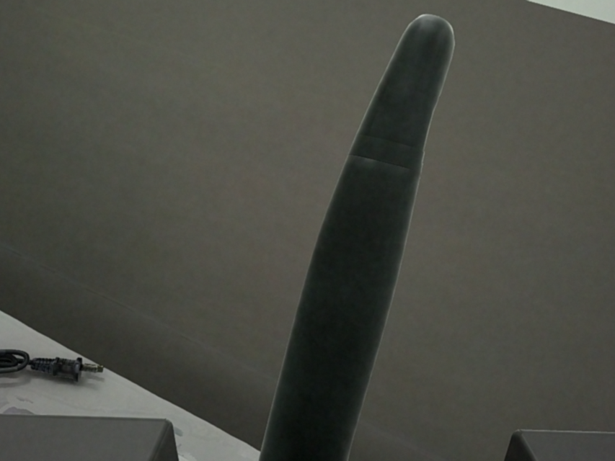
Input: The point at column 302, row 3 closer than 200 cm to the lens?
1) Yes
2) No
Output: 1)
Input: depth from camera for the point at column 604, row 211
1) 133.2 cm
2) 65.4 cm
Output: 2)
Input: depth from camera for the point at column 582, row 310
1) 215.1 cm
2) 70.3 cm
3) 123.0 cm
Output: 2)
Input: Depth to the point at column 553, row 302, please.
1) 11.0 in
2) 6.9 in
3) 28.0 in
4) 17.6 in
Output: 3)
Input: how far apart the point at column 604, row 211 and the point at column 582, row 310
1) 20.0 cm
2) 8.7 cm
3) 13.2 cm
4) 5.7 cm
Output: 3)
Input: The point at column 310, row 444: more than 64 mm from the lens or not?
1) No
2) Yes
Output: 2)
